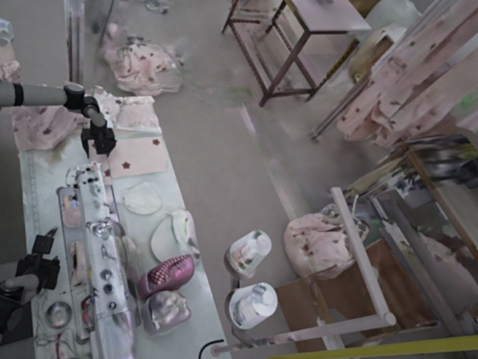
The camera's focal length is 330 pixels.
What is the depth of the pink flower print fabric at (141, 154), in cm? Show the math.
Actual size ≈ 22.8 cm
Endpoints: (108, 160), (165, 151)
Size in the image = √((165 - 108)² + (160 - 151)²) = 58 px
Depth = focal length × actual size / size in the image = 330 × 22.8 / 58 = 129.7 cm
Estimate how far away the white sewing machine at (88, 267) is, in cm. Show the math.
Actual size ≈ 18.4 cm
Endpoints: (67, 270), (129, 263)
Size in the image = √((129 - 67)² + (270 - 263)²) = 62 px
Depth = focal length × actual size / size in the image = 330 × 18.4 / 62 = 97.9 cm
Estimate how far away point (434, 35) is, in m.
1.768
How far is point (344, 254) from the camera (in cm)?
178.7
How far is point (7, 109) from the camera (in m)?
1.142
